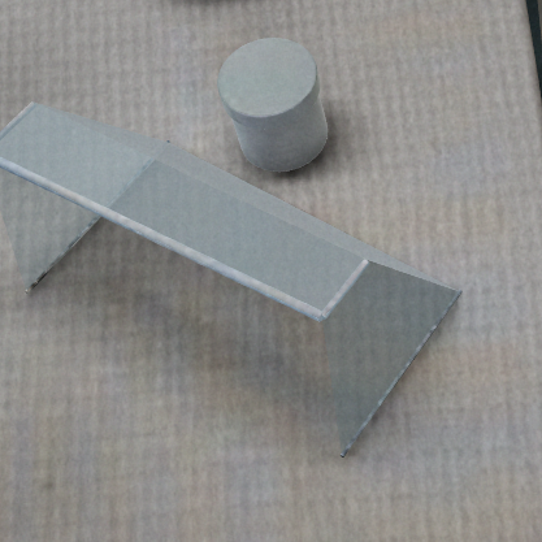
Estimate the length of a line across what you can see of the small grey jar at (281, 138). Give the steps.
Physical span ≈ 4.5 cm
Endpoints: (241, 150), (327, 125)
Span in the image = √((327 - 241)² + (150 - 125)²) = 90 px
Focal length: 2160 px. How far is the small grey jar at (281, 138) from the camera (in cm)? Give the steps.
Distance = focal length · physical span / span in the image = 2160 · 4.5 / 90 = 108.0 cm
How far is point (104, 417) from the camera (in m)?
1.03
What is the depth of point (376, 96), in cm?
112.1
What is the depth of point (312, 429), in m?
1.01
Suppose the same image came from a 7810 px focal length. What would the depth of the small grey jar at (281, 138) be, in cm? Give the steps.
Distance = focal length · physical span / span in the image = 7810 · 4.5 / 90 = 390.5 cm
